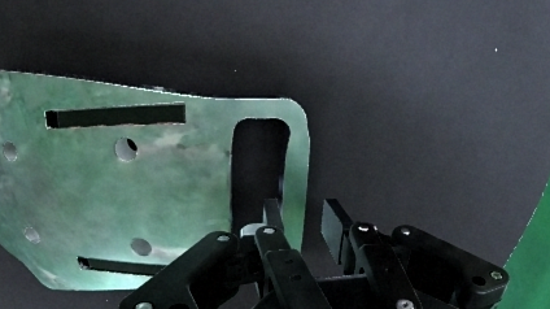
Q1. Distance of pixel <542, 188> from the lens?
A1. 0.206 metres

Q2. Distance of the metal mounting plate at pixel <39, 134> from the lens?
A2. 0.165 metres

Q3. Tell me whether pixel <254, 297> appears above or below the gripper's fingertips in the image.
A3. below

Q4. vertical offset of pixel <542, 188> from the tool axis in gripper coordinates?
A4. 0.011 metres down

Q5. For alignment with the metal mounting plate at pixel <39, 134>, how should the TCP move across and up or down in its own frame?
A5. 0.169 metres to the left and 0.047 metres up

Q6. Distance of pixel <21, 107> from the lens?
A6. 0.159 metres

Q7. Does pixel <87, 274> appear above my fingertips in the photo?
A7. no

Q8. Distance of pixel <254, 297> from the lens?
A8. 0.230 metres

